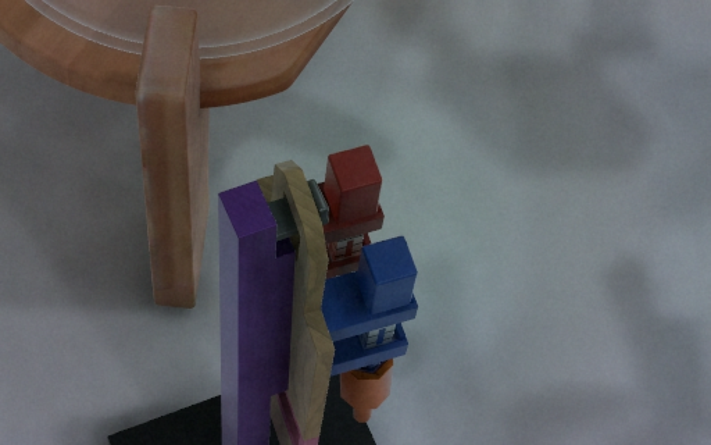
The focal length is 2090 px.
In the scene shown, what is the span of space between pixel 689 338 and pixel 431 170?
11.2 centimetres

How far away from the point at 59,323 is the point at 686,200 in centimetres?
23.2

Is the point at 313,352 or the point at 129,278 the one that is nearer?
the point at 313,352

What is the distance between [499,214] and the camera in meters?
0.760

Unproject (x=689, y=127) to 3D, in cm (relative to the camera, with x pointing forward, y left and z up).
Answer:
(78.3, -12.5, 3.6)

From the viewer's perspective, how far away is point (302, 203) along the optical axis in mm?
526

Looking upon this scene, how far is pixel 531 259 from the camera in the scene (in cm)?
75.2

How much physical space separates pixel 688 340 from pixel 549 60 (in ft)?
0.408

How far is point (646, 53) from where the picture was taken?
79.8cm

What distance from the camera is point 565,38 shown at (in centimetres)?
79.9

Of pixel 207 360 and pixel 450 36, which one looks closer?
pixel 207 360

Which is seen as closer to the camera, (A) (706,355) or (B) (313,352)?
(B) (313,352)

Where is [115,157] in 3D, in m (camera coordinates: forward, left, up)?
(0.764, 0.088, 0.024)

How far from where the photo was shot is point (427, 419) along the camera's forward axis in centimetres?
72.0

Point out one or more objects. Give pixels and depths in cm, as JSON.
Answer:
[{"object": "orange cylinder", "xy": [368, 398], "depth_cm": 61.2}, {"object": "wooden dispenser stand", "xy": [172, 227], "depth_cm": 68.1}]

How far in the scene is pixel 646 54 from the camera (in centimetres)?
79.7

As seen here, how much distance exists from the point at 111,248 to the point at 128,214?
15mm

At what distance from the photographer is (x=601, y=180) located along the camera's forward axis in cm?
77.0
